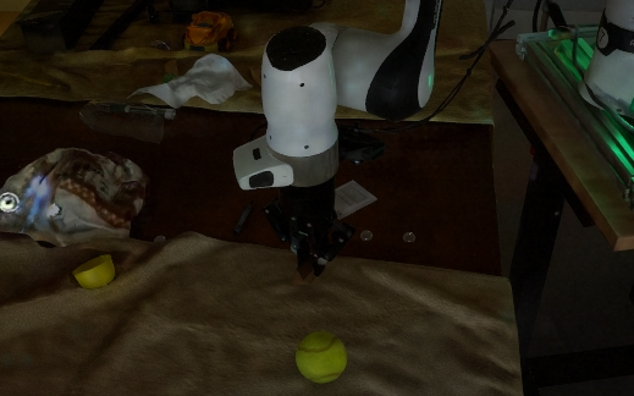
Prompt: what is distance of the white tissue near (209, 72) to the camera
Response: 160 cm

Prompt: Can you see whether the plastic bag near (106, 113) or the point at (343, 5) is farther from the camera?
Response: the point at (343, 5)

Prompt: Checking: how far is the point at (149, 149) from my camera right now?
Response: 148 cm

Prompt: What's the depth to the point at (61, 25)?
Response: 170 cm

Prompt: Which has the lower depth value, the point at (475, 285) or the point at (25, 158)?
Response: the point at (475, 285)

Prompt: Tell me: the point at (49, 110) or the point at (365, 198), which is nearer the camera?
Response: the point at (365, 198)

